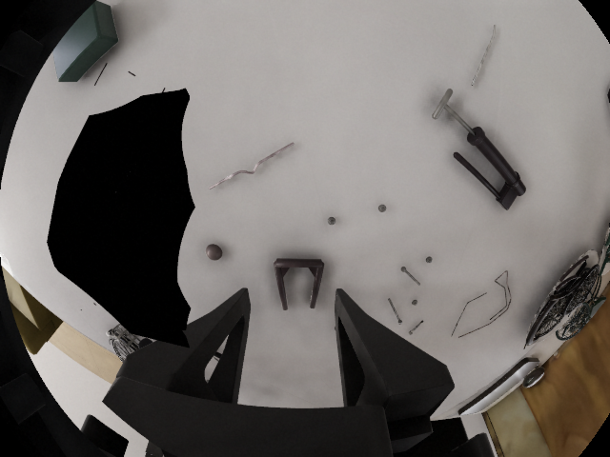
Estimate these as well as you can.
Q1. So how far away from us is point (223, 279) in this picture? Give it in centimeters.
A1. About 14.2 cm.

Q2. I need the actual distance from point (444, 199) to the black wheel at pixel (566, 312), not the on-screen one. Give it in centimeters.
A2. Straight line: 22.8 cm.

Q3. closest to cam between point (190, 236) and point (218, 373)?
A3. Point (218, 373).

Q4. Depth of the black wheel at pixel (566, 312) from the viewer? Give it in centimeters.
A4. It's 14.2 cm away.

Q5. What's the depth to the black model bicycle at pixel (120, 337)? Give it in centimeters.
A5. That's 15.6 cm.

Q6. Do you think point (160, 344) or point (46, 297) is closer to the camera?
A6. I'd say point (160, 344).

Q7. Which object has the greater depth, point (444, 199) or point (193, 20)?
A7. Point (444, 199), by depth.

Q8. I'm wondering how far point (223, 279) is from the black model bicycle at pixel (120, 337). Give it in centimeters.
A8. My estimate is 12.8 cm.

